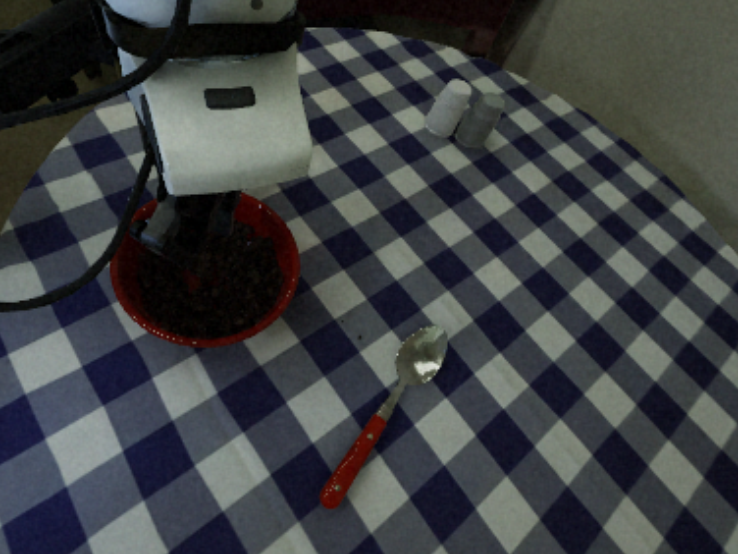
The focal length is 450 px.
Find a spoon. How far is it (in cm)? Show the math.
Location: (411, 368)
Edges: (337, 506), (437, 326)
Span in the image = √((437 − 337)² + (506 − 326)²) = 206 px
True span ≈ 18.6 cm
Distance from the camera = focal length × true span / span in the image = 450 × 18.6 / 206 = 40.6 cm
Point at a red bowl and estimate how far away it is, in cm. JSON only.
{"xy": [258, 215], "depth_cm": 44.5}
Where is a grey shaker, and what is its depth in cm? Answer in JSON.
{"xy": [474, 138], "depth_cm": 61.4}
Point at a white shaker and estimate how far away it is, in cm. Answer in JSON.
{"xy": [436, 124], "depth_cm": 61.9}
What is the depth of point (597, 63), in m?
0.942
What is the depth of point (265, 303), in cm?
41.5
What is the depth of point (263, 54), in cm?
19.6
